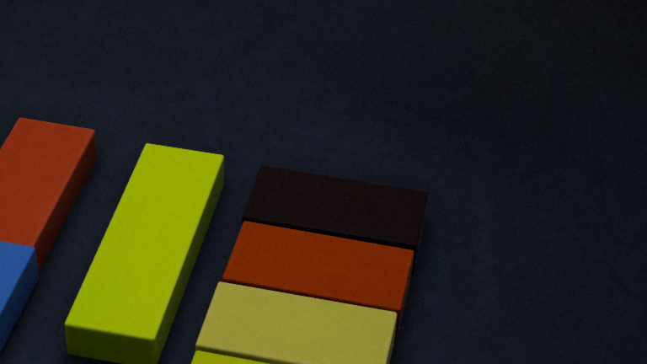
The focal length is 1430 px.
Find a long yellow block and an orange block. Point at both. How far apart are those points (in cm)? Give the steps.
Long yellow block: at (173, 199), depth ≈ 47.8 cm
Orange block: at (269, 262), depth ≈ 45.7 cm
Gap across the image ≈ 3.8 cm
Depth gap = 47.8 - 45.7 = 2.1 cm
Straight-line distance = sqrt(gap across the image^2 + depth gap^2) = sqrt(3.8^2 + 2.1^2) = 4.3 cm
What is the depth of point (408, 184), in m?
0.51
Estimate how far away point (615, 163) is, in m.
0.53
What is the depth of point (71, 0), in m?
0.59
